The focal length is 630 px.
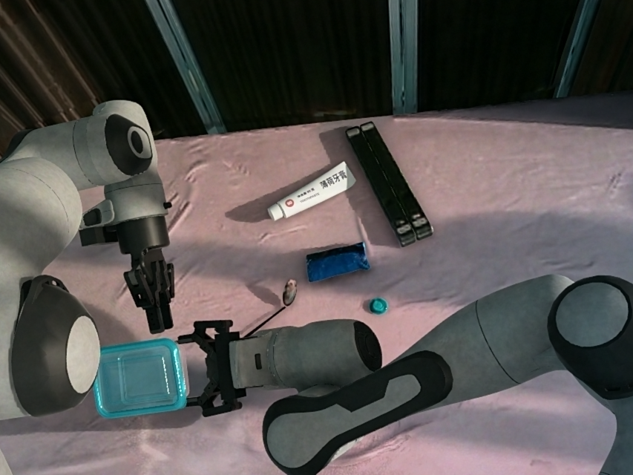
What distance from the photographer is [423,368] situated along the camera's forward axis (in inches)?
28.37

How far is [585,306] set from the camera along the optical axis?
59.2 centimetres

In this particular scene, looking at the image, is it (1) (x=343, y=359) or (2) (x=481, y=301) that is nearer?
(2) (x=481, y=301)

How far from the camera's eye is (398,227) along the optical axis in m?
1.128

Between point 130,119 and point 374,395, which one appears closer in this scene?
point 374,395

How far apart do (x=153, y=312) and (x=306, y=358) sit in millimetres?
253

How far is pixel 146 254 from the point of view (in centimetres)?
94.2

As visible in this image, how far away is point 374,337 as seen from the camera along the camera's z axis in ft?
2.836

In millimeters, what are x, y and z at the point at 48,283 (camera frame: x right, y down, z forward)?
(-238, 41, 563)

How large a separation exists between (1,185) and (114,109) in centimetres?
34.8

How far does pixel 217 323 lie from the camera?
0.964 metres

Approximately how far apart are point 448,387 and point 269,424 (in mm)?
225

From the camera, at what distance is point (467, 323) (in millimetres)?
741

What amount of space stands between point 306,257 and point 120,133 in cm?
41.2

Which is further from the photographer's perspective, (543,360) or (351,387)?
(351,387)

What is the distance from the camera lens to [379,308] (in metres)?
1.081

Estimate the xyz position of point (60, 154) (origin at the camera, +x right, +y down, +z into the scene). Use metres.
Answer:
(-0.340, -0.110, 0.840)
